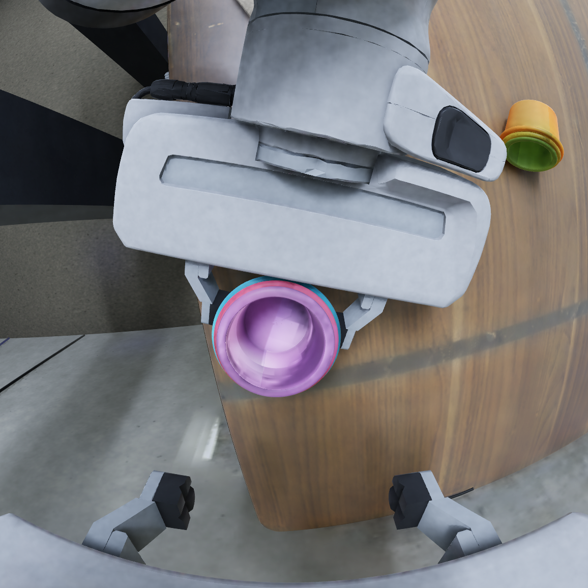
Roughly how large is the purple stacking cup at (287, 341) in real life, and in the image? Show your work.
True span ≈ 6.5 cm
Endpoints: (216, 341), (335, 341)
Apparent span = 335 - 216 = 119 px
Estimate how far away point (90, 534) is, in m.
0.062
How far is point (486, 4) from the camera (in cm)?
21.6
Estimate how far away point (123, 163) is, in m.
0.141
